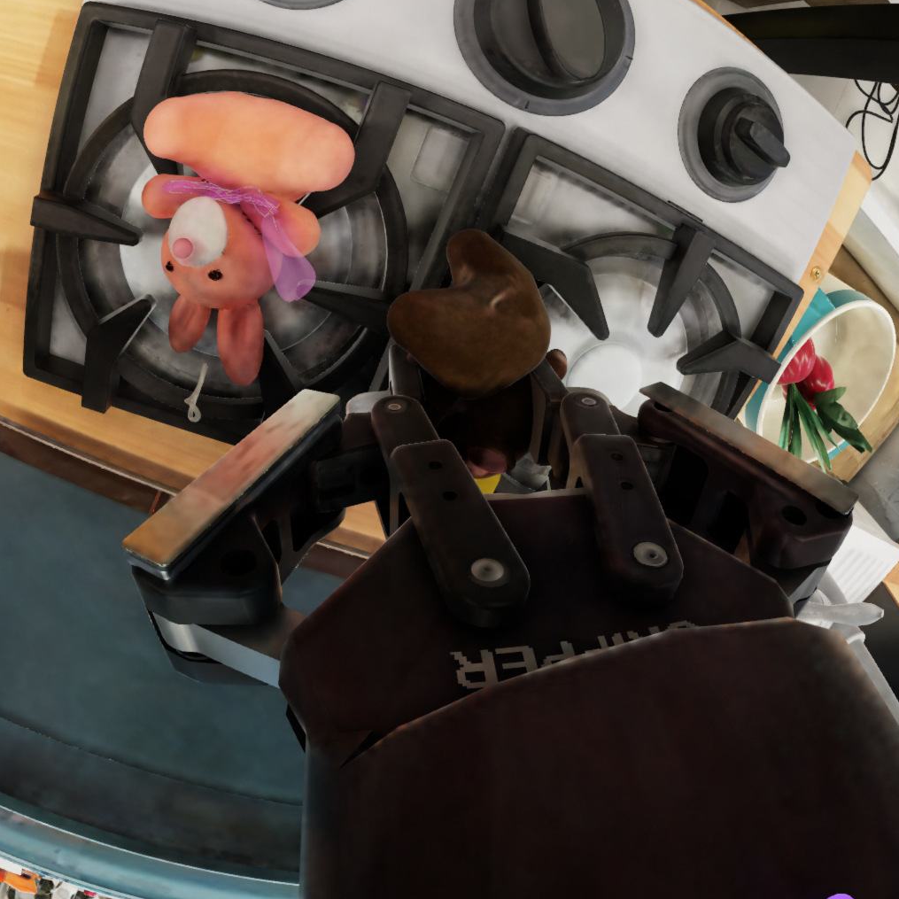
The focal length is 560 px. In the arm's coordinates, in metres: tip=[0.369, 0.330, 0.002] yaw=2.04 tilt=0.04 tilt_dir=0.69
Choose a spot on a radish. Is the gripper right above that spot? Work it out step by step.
Radish: pixel (790, 419)
Where the gripper would land: (450, 335)
Error right in the image ≈ 0.232 m
Error up in the image ≈ -0.080 m
Image right, in the arm's axes = (cos(yaw), sin(yaw)) = (cos(2.04), sin(2.04)) = (-0.452, 0.892)
Image up, in the arm's axes = (-sin(yaw), cos(yaw)) = (-0.892, -0.452)
Move = error right × image right + error up × image up = 0.232 × (-0.452, 0.892) + (-0.080) × (-0.892, -0.452) = (-0.034, 0.243) m
Target = tip + move = (0.369, 0.330) + (-0.034, 0.243) = (0.335, 0.573) m
Distance to move = √((-0.034)² + 0.243²) = 0.245 m
Lined up (within 0.02 m)? 0.245 ≥ 0.02, so no
